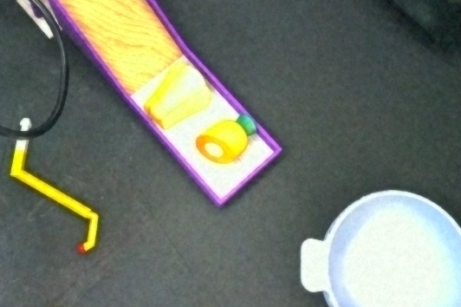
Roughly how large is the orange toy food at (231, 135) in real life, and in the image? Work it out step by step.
Physical size ~ 5.3 cm
Opposite edges: (204, 156), (252, 120)
Apparent size = sqrt((252 - 204)**2 + (156 - 120)**2) = 60 px
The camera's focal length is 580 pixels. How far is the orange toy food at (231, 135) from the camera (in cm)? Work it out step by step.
Depth = focal length * physical size / apparent size = 580 * 5.3 / 60 = 51.2 cm
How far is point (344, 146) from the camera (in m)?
0.525
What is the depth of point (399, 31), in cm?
57.1
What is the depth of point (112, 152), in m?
0.509
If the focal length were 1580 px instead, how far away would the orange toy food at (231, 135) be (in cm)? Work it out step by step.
Depth = focal length * physical size / apparent size = 1580 * 5.3 / 60 = 139.6 cm
